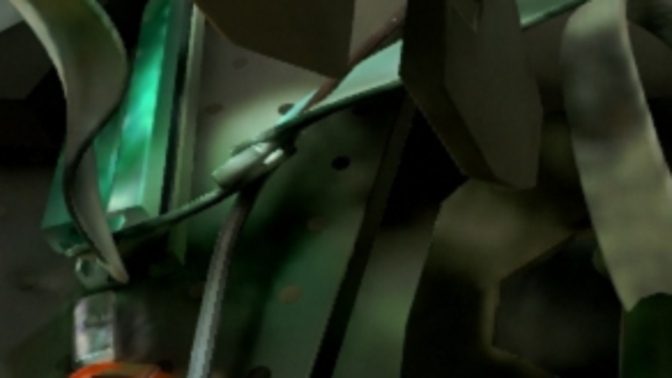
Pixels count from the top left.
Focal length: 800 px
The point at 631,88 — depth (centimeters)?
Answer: 18.6
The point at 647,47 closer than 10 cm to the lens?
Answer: no
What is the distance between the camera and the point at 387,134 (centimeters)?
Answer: 25.1
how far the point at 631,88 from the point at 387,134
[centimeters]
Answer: 8.5
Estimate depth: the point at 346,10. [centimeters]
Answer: 12.3
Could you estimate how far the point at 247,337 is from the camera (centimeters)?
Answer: 20.4
